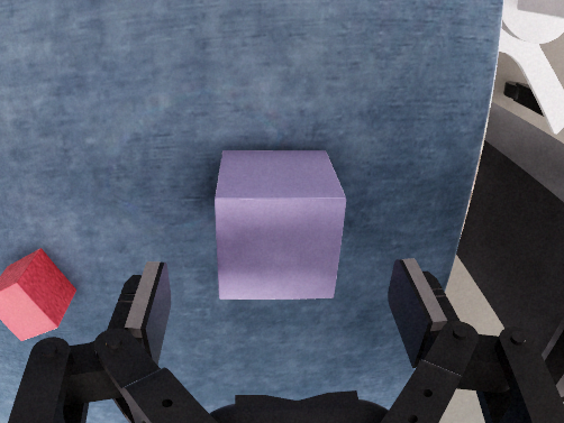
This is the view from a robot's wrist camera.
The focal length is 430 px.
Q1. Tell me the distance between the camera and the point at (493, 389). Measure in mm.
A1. 119 mm

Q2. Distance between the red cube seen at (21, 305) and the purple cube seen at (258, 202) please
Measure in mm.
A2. 150 mm

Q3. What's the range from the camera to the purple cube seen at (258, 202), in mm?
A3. 160 mm

